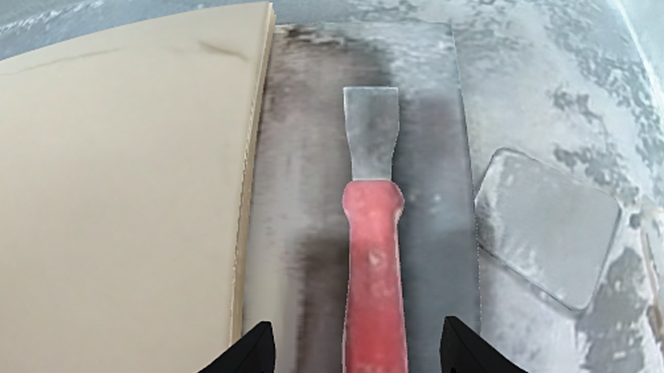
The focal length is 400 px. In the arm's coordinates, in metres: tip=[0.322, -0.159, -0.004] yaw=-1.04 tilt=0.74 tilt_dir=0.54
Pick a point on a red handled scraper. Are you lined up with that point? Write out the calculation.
Red handled scraper: at (376, 266)
Where the gripper would land if lowered straight down: (358, 332)
Offset right in the picture: about 0.008 m
Offset up in the picture: about 0.030 m
Picture right, in the arm's axes = (cos(yaw), sin(yaw)) = (cos(-1.04), sin(-1.04)) = (0.506, -0.862)
Picture up, in the arm's axes = (-sin(yaw), cos(yaw)) = (0.862, 0.506)
Move = offset right * picture right + offset up * picture up = 0.008 * (0.506, -0.862) + 0.030 * (0.862, 0.506) = (0.030, 0.008) m
Goal = tip + move = (0.322, -0.159) + (0.030, 0.008) = (0.352, -0.151) m
Distance to move = sqrt(0.030^2 + 0.008^2) = 0.031 m
Lined up (within 0.02 m)? 0.031 >= 0.02, so no
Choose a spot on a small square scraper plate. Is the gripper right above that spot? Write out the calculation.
Small square scraper plate: at (542, 203)
Where the gripper would land if lowered straight down: (358, 332)
Offset right in the picture: about 0.114 m
Offset up in the picture: about 0.071 m
Picture right, in the arm's axes = (cos(yaw), sin(yaw)) = (cos(-1.04), sin(-1.04)) = (0.506, -0.862)
Picture up, in the arm's axes = (-sin(yaw), cos(yaw)) = (0.862, 0.506)
Move = offset right * picture right + offset up * picture up = 0.114 * (0.506, -0.862) + 0.071 * (0.862, 0.506) = (0.119, -0.062) m
Goal = tip + move = (0.322, -0.159) + (0.119, -0.062) = (0.441, -0.221) m
Distance to move = sqrt(0.119^2 + (-0.062)^2) = 0.134 m
Lined up (within 0.02 m)? 0.134 >= 0.02, so no
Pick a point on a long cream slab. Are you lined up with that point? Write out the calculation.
Long cream slab: at (270, 21)
Where the gripper would land if lowered straight down: (358, 332)
Offset right in the picture: about -0.053 m
Offset up in the picture: about 0.174 m
Picture right, in the arm's axes = (cos(yaw), sin(yaw)) = (cos(-1.04), sin(-1.04)) = (0.506, -0.862)
Picture up, in the arm's axes = (-sin(yaw), cos(yaw)) = (0.862, 0.506)
Move = offset right * picture right + offset up * picture up = -0.053 * (0.506, -0.862) + 0.174 * (0.862, 0.506) = (0.123, 0.134) m
Goal = tip + move = (0.322, -0.159) + (0.123, 0.134) = (0.445, -0.025) m
Distance to move = sqrt(0.123^2 + 0.134^2) = 0.182 m
Lined up (within 0.02 m)? 0.182 >= 0.02, so no
